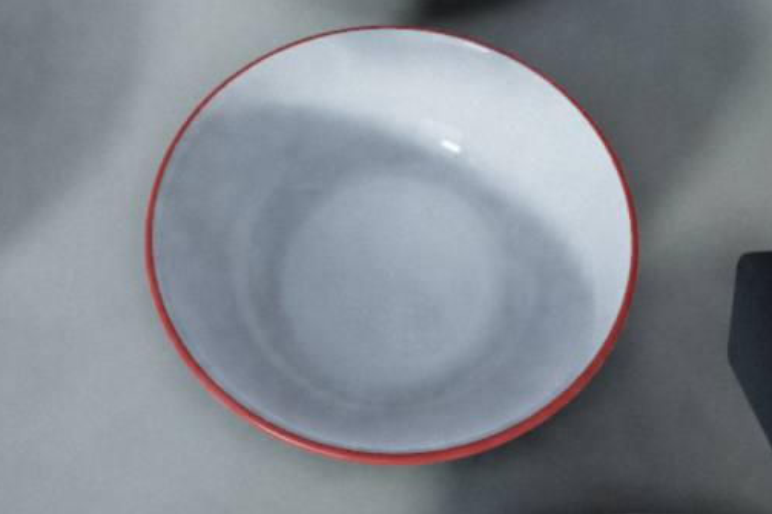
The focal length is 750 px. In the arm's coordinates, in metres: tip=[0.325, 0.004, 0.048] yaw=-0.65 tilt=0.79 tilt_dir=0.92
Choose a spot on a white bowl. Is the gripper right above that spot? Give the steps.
White bowl: pixel (478, 275)
Where the gripper would land: (344, 413)
Error right in the picture ≈ 0.027 m
Error up in the picture ≈ 0.029 m
Picture right, in the arm's axes = (cos(yaw), sin(yaw)) = (cos(-0.65), sin(-0.65)) = (0.796, -0.605)
Picture up, in the arm's axes = (-sin(yaw), cos(yaw)) = (0.605, 0.796)
Move = error right × picture right + error up × picture up = 0.027 × (0.796, -0.605) + 0.029 × (0.605, 0.796) = (0.039, 0.007) m
Goal = tip + move = (0.325, 0.004) + (0.039, 0.007) = (0.364, 0.011) m
Distance to move = √(0.039² + 0.007²) = 0.040 m
Lined up (within 0.02 m)? 0.040 ≥ 0.02, so no
